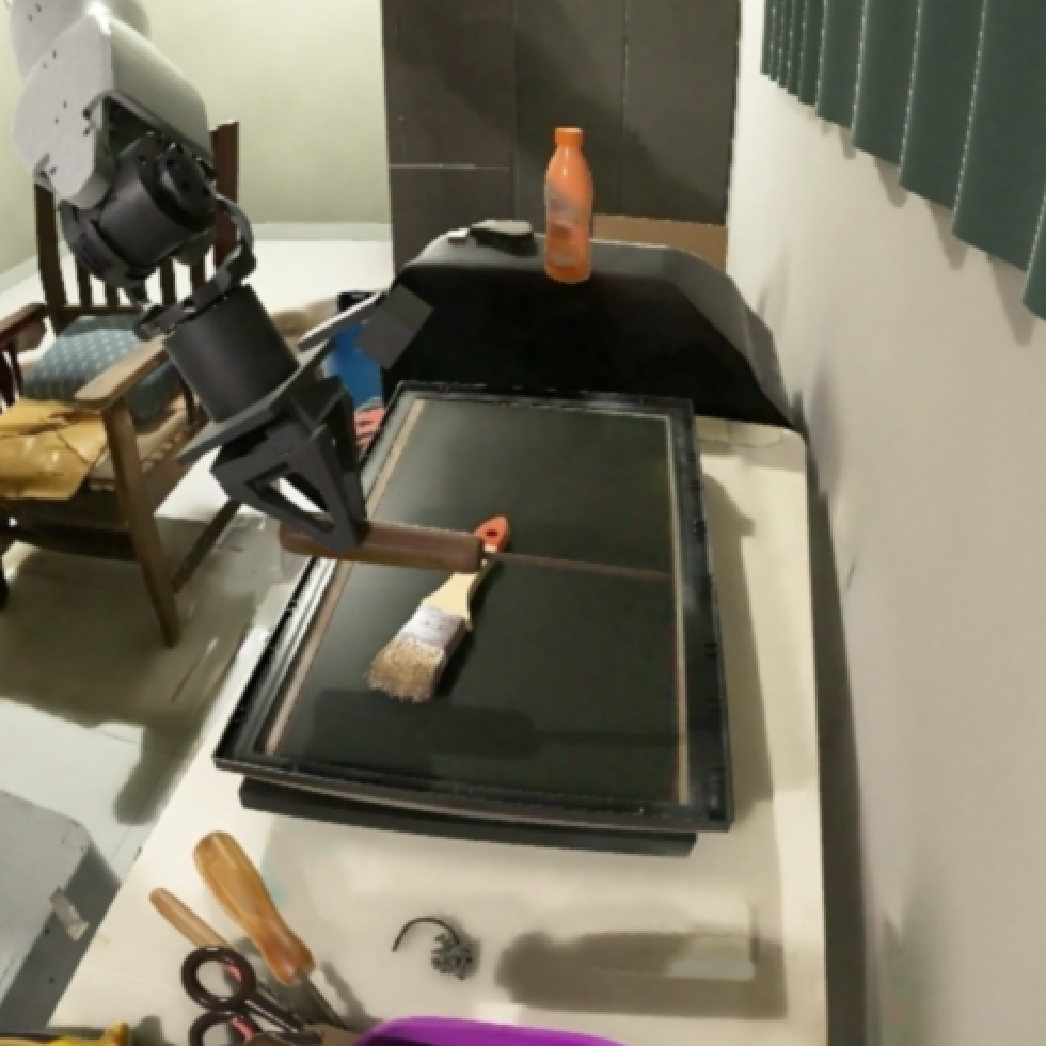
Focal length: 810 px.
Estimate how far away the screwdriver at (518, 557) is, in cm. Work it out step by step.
Real span ≈ 22.4 cm
Endpoints: (277, 531), (670, 574)
Span in the image = √((670 − 277)² + (574 − 531)²) = 395 px
Depth = focal length × real span / span in the image = 810 × 22.4 / 395 = 45.9 cm
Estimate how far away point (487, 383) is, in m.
0.894
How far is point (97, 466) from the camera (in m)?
1.401
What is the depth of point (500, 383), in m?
0.890
